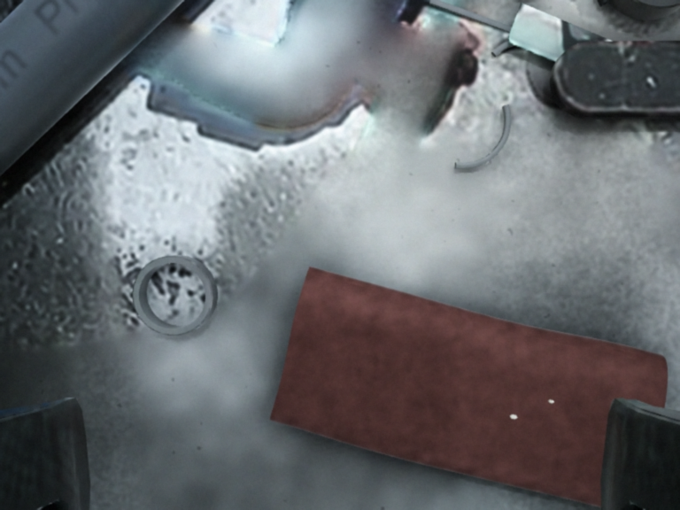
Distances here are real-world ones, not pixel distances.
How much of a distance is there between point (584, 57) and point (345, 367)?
10.1cm

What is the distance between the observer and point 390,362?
0.589 feet

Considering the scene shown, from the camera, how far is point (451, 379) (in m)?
0.18

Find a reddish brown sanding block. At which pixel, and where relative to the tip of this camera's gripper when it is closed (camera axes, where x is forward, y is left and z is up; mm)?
(513, 395), offset (99, -43, -13)

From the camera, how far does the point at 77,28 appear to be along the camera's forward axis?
0.17 meters

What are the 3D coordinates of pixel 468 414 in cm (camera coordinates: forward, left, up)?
(17.9, -3.2, -4.0)

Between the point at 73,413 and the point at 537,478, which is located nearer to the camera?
the point at 73,413

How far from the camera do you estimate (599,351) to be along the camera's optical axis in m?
0.18

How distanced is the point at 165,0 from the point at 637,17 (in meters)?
0.12

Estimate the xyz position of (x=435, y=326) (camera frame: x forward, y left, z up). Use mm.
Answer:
(180, -24, -18)

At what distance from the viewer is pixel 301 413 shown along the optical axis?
0.18 metres

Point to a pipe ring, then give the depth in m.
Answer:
[207, 275], 0.194 m

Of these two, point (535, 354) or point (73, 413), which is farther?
point (535, 354)

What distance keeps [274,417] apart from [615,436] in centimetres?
12.0

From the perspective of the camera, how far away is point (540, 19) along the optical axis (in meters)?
0.19

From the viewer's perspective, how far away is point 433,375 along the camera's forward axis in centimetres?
17.9

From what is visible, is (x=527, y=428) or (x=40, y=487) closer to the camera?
(x=40, y=487)

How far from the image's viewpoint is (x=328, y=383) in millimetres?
181
